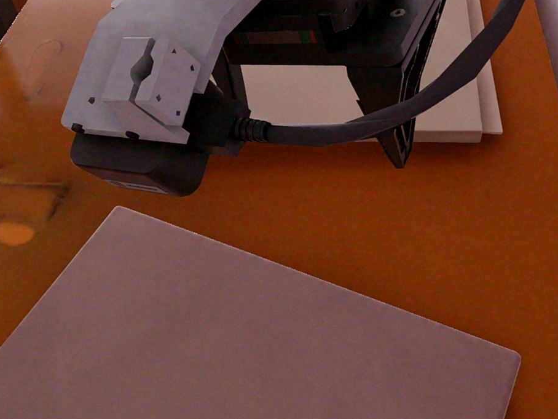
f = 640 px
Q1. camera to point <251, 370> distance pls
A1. roughly 12.4 in

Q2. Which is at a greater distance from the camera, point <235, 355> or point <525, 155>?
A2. point <525, 155>

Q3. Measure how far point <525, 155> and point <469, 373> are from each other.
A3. roughly 8.2 in

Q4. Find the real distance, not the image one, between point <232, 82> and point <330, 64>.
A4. roughly 4.1 in

